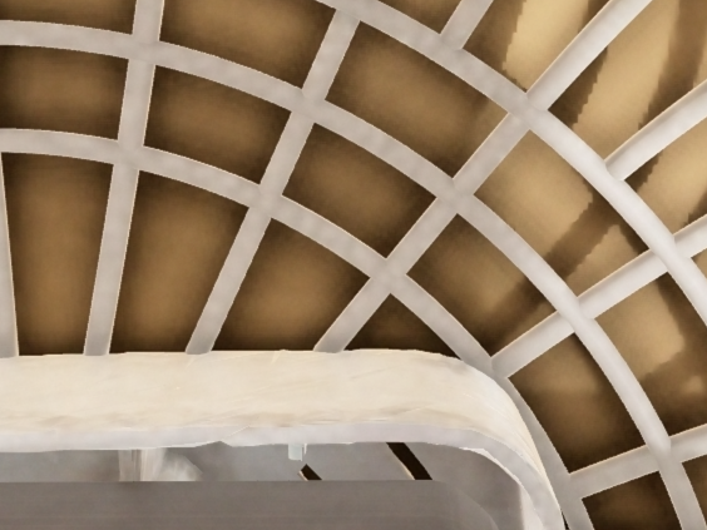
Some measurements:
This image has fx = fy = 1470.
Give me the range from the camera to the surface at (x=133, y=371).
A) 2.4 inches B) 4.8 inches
B
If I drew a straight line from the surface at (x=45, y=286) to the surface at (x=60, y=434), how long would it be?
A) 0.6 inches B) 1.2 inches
B
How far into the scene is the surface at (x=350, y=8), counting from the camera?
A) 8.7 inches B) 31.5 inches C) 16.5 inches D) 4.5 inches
D
